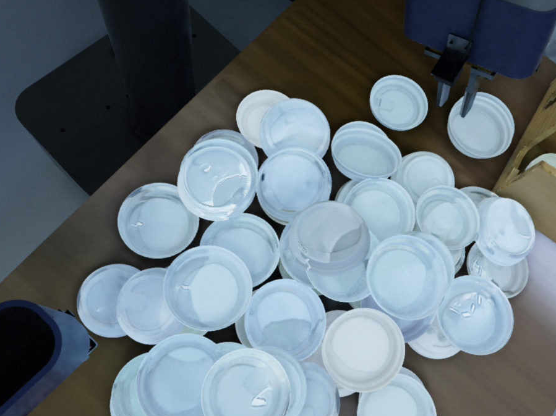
> Give me the depth of the white lid at (x=485, y=126). Give it in cm.
64.2 cm
> So how far is the spot at pixel (x=10, y=407) from the spot at pixel (x=194, y=187) (cm)?
30.7 cm
> How far off is the spot at pixel (x=26, y=91) from whoever took this picture (cm)?
127.5 cm
> Taking depth into account, what's the distance between the white lid at (x=485, y=126) and the spot at pixel (x=26, y=91) (cm)?
113.9 cm
> Guess how far the spot at pixel (x=10, y=407) is from the lens. Give it in cm.
26.2 cm
> How far does the camera sit from the spot at pixel (x=389, y=276) (cm)?
50.6 cm
> Could you estimate how far the spot at pixel (x=119, y=197) is from the camera (cm)?
57.4 cm
